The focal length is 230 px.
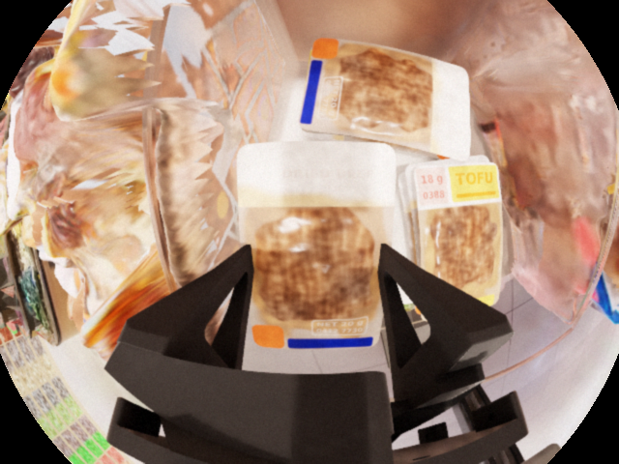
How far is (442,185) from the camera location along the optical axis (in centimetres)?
14.0

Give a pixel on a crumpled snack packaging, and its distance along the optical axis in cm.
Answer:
[73,230], 6.1 cm

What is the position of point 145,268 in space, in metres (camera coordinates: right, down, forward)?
(-0.066, 0.015, 0.075)

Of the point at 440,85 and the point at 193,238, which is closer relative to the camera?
the point at 193,238

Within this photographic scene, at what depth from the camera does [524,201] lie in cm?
12.3

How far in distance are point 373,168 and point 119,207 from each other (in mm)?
121

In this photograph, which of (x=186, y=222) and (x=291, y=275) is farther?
(x=291, y=275)

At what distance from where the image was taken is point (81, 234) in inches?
2.54

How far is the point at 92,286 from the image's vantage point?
3.00 inches

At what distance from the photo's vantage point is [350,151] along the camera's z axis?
106mm

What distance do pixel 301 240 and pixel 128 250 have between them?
86mm

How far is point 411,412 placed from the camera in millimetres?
64

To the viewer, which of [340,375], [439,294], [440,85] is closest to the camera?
[340,375]

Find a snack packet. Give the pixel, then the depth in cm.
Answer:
(313, 302), 12.1 cm

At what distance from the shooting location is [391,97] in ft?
0.417

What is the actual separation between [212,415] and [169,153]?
6.9 centimetres

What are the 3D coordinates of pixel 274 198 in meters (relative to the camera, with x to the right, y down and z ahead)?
(-0.017, -0.016, 0.112)

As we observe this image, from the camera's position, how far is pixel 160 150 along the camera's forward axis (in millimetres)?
53

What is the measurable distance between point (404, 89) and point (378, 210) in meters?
0.091
